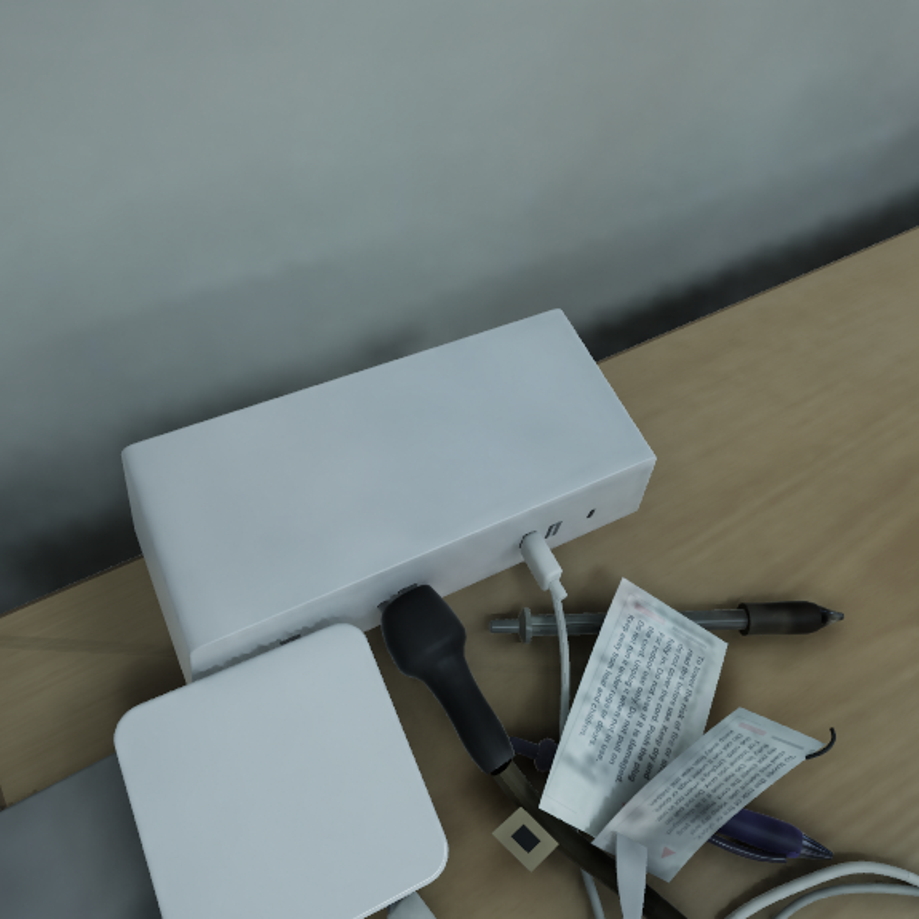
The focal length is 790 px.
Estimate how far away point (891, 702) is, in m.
0.32
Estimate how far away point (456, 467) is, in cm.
27.2
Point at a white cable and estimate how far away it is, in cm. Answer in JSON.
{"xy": [807, 897], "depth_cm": 27.7}
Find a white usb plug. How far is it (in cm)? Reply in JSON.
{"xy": [544, 572], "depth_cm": 28.3}
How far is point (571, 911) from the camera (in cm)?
26.4
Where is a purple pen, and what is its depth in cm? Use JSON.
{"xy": [769, 830], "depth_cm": 27.6}
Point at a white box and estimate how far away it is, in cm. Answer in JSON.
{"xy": [269, 563], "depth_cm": 24.5}
